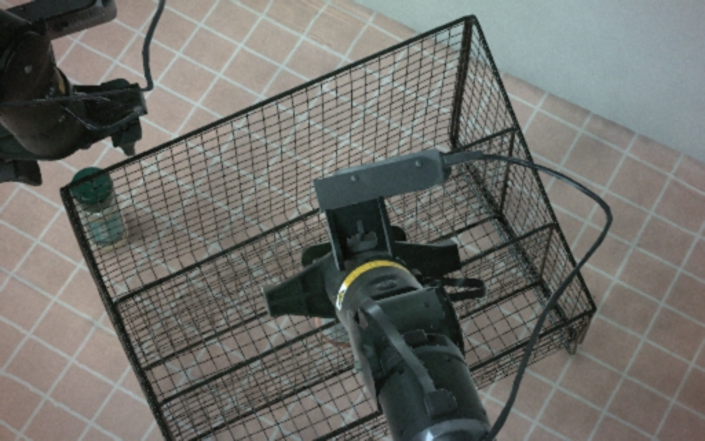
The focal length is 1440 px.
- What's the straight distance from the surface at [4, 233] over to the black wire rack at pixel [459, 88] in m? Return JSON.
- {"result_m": 0.44}
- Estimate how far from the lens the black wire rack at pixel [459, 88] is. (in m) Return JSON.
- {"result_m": 1.24}
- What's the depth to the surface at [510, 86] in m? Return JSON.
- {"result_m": 1.39}
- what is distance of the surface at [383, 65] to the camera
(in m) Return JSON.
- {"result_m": 1.40}
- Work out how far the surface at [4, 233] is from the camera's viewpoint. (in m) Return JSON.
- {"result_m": 1.32}
